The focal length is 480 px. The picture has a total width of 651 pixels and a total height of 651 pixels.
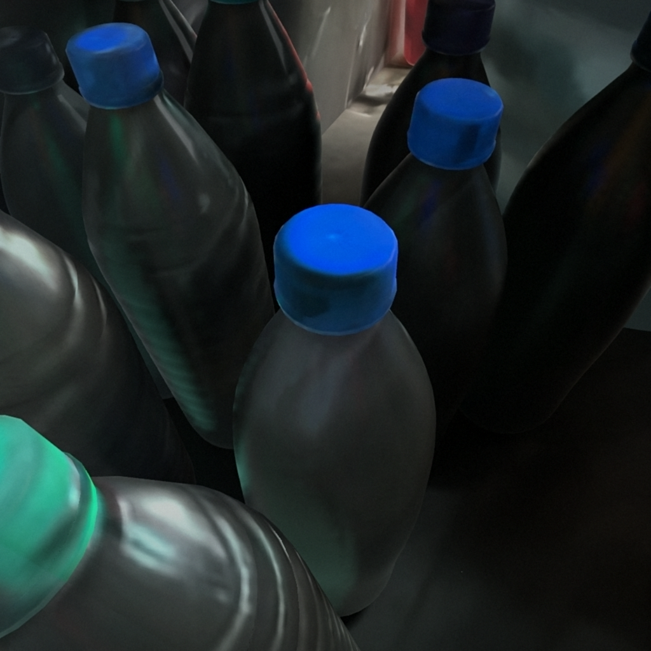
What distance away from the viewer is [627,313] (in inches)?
9.62

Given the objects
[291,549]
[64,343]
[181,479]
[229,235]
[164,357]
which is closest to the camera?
[291,549]

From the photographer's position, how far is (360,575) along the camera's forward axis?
19.9cm

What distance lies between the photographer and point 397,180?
18.1cm

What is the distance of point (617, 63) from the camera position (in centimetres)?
24.3

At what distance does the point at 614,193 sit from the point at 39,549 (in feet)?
0.73

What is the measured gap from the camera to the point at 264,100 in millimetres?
235

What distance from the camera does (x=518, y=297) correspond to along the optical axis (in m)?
0.25

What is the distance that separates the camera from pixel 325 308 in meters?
0.11

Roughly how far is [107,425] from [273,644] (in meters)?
0.13

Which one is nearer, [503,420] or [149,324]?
[149,324]

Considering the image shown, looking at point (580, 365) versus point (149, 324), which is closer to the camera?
point (149, 324)

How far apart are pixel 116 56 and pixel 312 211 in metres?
0.10

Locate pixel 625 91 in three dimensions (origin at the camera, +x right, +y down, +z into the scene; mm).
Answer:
(118, -92, 187)

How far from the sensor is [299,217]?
0.384 feet

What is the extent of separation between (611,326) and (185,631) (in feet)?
0.80

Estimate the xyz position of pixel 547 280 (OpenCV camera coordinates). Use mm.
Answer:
(108, -22, 233)

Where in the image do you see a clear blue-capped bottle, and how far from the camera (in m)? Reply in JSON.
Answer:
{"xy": [344, 505], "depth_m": 0.146}
